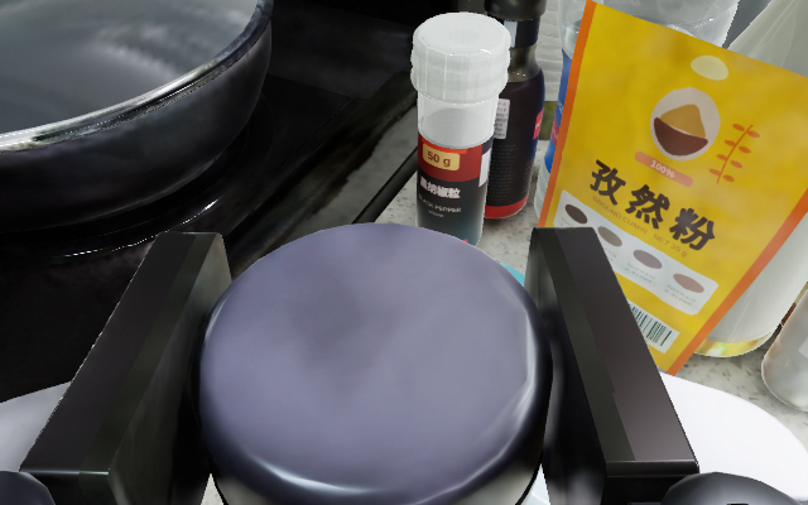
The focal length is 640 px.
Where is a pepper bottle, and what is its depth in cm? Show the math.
Pixel: (458, 154)
Edges: (416, 168), (489, 170)
Size in pixels = √((489 − 416)² + (170 − 168)²) = 73 px
Actual size ≈ 4.2 cm
Depth = focal length × actual size / size in pixels = 640 × 4.2 / 73 = 36.8 cm
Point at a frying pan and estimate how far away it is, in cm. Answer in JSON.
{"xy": [124, 176], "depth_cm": 30.4}
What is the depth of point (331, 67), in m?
0.457
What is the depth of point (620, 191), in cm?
30.5
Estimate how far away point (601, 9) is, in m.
0.269
